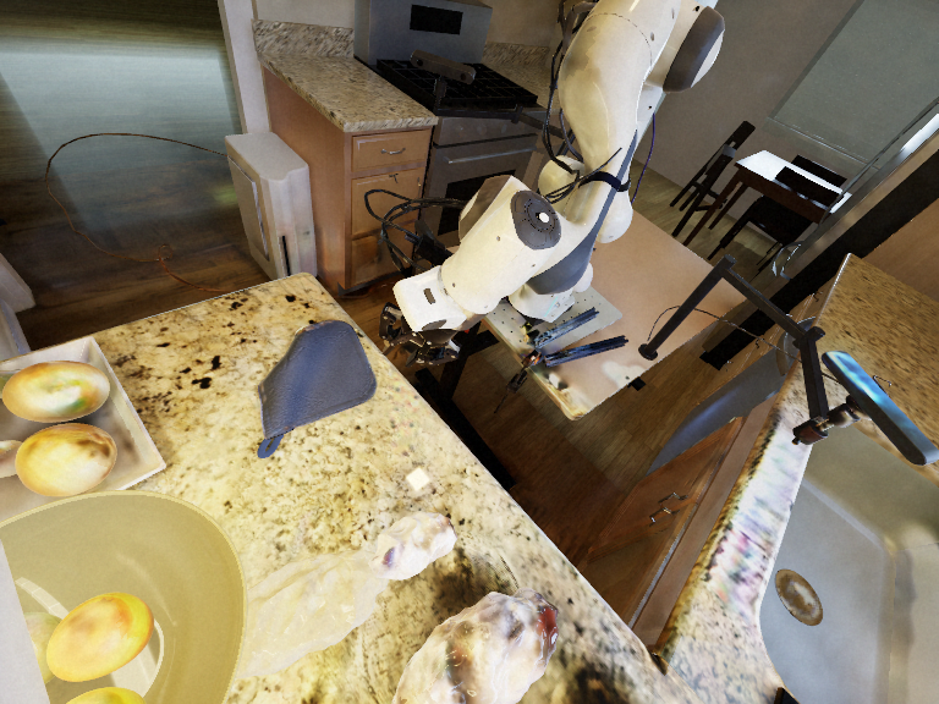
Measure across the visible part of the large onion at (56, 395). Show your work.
Real size: about 7.6 cm
Endpoints: (56, 360), (56, 421)
Apparent size = 421 - 360 = 61 px
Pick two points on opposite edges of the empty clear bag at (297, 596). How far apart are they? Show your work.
Real size: about 10.4 cm
Endpoints: (283, 567), (322, 650)
Apparent size = sqrt((322 - 283)^2 + (650 - 567)^2) = 92 px
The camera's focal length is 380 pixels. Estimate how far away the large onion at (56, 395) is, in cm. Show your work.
Depth = focal length * real size / apparent size = 380 * 7.6 / 61 = 47.3 cm
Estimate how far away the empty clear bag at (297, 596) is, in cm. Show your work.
Depth = focal length * real size / apparent size = 380 * 10.4 / 92 = 43.0 cm
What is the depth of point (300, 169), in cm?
159.6
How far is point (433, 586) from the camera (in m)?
0.50
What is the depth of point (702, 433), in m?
1.42
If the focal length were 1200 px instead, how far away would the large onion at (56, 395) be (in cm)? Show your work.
Depth = focal length * real size / apparent size = 1200 * 7.6 / 61 = 149.5 cm
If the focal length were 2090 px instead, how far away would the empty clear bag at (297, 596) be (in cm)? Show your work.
Depth = focal length * real size / apparent size = 2090 * 10.4 / 92 = 236.3 cm
